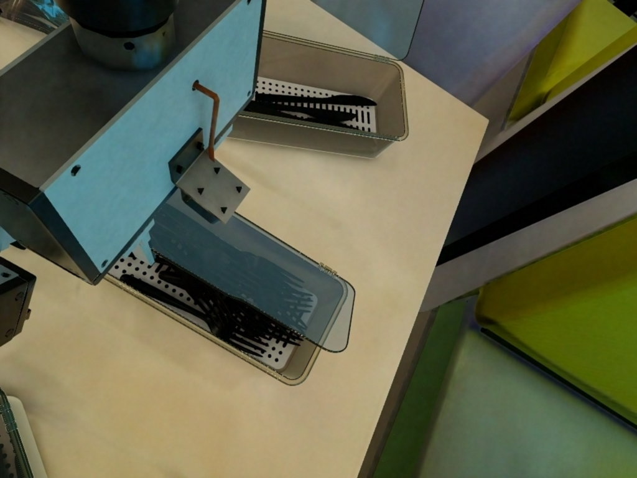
The range from the camera to the white perforated insert at (x=265, y=87) is 51 centimeters.
The camera is separated from the point at (x=114, y=239) by 20 centimeters.
The point at (x=44, y=238) is at a depth of 16 centimeters.
Depth-wise, the point at (x=256, y=334) exceeds the point at (x=140, y=63) by 25 centimeters.
The z-distance from the camera to the point at (x=11, y=292) is 22 centimeters.
Of the point at (x=286, y=183) and the point at (x=21, y=179), the more remote from the camera is the point at (x=286, y=183).
